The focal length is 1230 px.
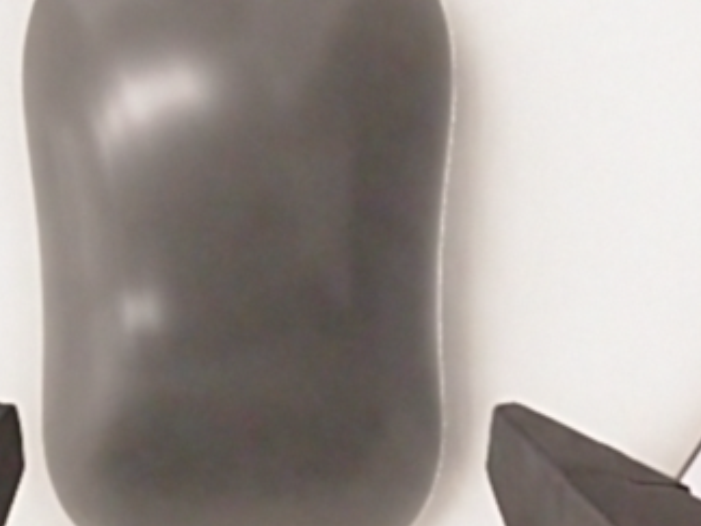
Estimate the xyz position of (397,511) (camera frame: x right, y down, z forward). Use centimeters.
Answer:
(0.7, 3.9, 19.7)

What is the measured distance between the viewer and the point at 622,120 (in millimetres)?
202

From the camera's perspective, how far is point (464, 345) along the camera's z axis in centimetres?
20.9

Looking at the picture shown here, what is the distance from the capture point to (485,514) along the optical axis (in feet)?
0.710

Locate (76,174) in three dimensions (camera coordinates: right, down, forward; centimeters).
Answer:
(-3.7, -1.2, 16.6)

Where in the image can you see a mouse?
(293, 100)

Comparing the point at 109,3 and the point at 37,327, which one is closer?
the point at 109,3

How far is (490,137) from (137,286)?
0.218 feet

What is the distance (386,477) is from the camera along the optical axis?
7.45 inches

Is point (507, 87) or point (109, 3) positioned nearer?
point (109, 3)

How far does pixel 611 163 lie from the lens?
203mm

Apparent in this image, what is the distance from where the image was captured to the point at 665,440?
21.5 centimetres

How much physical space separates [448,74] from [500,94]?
0.087ft

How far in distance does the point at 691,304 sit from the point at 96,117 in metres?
0.105

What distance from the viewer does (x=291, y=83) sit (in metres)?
0.162

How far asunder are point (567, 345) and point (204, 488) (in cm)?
6.7

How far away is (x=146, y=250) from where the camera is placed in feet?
0.538
